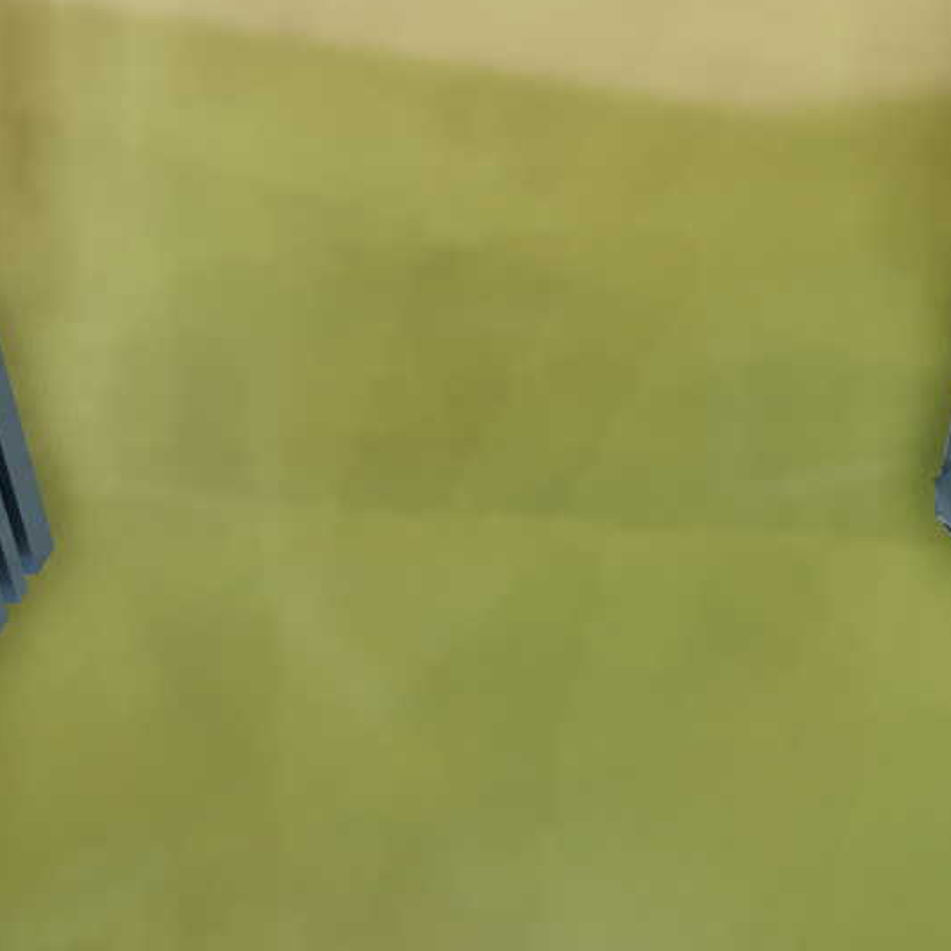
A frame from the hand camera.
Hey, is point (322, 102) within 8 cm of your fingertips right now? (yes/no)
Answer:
yes
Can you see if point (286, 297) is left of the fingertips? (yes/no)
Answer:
yes
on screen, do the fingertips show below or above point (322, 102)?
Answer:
Below.
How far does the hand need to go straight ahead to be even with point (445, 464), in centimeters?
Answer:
About 1.2 cm.
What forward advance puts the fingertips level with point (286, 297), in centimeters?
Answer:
Approx. 1.7 cm.
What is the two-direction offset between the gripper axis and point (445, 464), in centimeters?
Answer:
Left: 0.3 cm, down: 1.2 cm.
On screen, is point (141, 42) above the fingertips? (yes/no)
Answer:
Yes.
